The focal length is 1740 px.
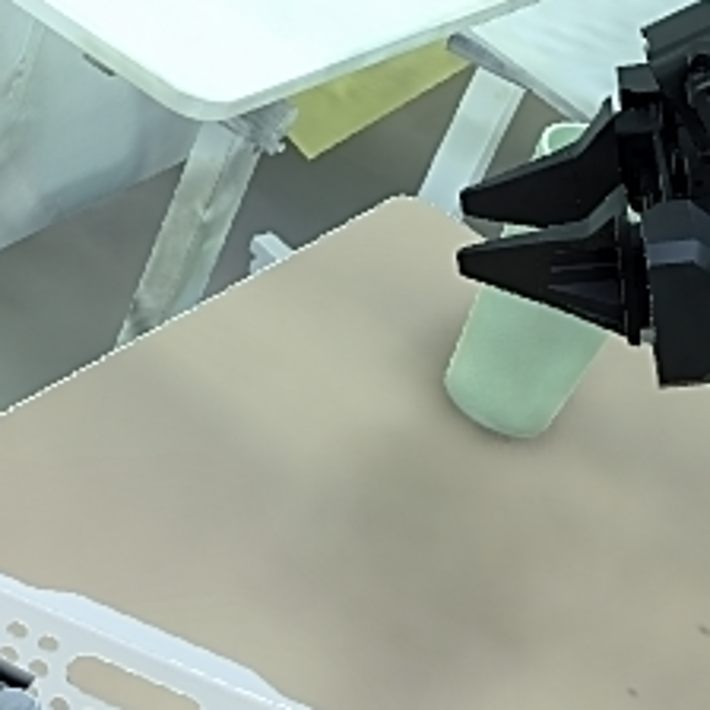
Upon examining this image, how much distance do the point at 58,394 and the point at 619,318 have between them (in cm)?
29.3

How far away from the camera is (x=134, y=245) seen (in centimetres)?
264.8

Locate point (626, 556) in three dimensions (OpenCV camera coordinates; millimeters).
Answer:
(141, 104, 912)

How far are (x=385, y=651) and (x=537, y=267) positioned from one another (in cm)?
20.1

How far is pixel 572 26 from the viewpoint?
2.315 metres

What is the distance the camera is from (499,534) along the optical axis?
34.90 inches

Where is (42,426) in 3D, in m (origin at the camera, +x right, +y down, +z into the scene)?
(-0.146, 0.033, 0.819)

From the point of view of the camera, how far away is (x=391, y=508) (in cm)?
87.0

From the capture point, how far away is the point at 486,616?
0.832 metres

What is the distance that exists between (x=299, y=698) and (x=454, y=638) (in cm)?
9.7

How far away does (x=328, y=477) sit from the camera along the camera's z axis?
34.27 inches

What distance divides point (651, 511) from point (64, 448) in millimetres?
330

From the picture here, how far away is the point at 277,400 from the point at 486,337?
0.119 m

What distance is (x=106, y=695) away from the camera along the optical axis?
70.6 centimetres

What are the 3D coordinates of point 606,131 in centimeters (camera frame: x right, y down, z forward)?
(10.7, -9.5, 73.5)

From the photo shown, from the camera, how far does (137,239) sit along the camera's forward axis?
8.745 feet

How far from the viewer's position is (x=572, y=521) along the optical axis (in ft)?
3.015
